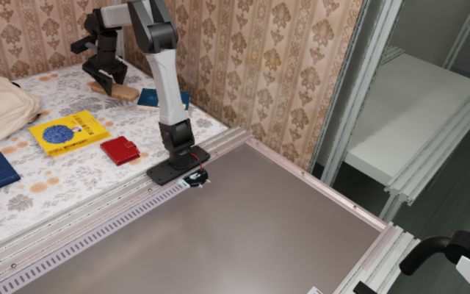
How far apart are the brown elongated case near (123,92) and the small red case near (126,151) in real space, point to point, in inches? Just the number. 8.9
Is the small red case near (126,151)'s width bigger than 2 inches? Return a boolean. true
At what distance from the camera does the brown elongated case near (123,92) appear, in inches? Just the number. 47.1
